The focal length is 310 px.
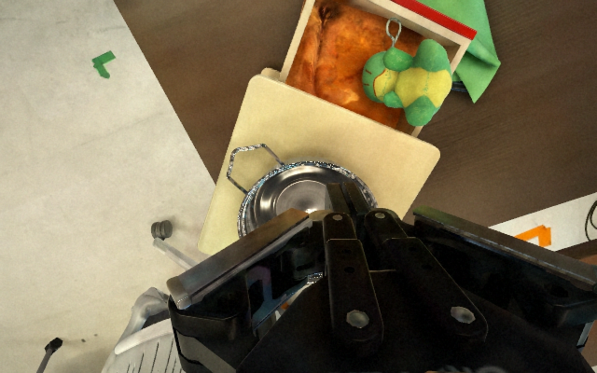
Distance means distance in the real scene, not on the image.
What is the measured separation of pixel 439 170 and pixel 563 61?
0.154m

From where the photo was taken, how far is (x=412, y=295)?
8.8 centimetres

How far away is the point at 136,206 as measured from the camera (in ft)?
3.773

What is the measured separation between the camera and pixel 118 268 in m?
1.258

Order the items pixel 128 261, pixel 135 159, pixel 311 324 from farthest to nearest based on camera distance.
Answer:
pixel 128 261 → pixel 135 159 → pixel 311 324

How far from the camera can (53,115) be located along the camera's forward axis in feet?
3.326

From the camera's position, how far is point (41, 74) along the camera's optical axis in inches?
37.94

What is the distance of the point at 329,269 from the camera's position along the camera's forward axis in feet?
0.305

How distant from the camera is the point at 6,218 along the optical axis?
45.69 inches

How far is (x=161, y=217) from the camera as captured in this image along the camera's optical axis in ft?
3.840

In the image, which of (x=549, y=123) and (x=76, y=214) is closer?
(x=549, y=123)

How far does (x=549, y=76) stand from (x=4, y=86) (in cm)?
136.5

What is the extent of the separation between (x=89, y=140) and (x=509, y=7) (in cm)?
117.9

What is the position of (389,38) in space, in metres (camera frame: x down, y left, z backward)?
(-0.109, -0.067, -0.230)

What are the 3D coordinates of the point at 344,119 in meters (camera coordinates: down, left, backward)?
(-0.046, -0.032, -0.217)

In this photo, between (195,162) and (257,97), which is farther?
(195,162)

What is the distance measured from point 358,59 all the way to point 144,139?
3.252 feet
